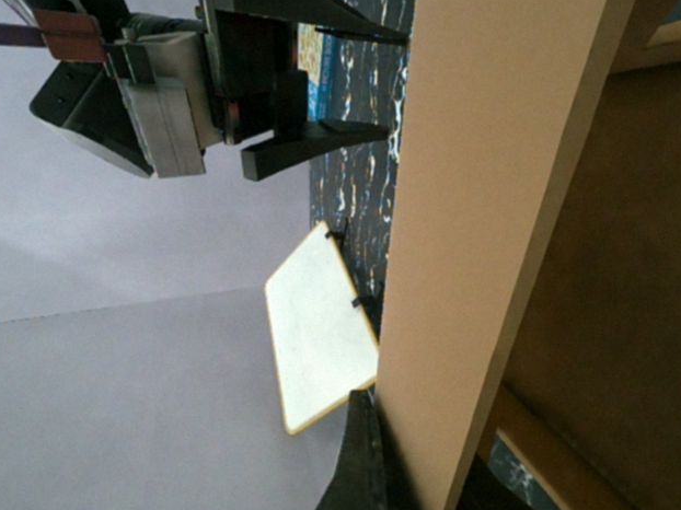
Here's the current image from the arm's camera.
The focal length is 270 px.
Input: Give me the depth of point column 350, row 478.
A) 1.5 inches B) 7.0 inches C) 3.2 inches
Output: A)
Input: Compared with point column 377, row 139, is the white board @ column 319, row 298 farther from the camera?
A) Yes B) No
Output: A)
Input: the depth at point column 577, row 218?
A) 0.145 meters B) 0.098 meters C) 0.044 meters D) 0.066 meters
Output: A)
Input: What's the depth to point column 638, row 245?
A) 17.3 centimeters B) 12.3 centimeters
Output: B)
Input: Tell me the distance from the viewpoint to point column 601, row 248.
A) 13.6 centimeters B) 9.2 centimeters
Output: A)
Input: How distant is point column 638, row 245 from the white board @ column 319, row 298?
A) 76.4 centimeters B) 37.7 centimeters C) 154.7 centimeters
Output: B)
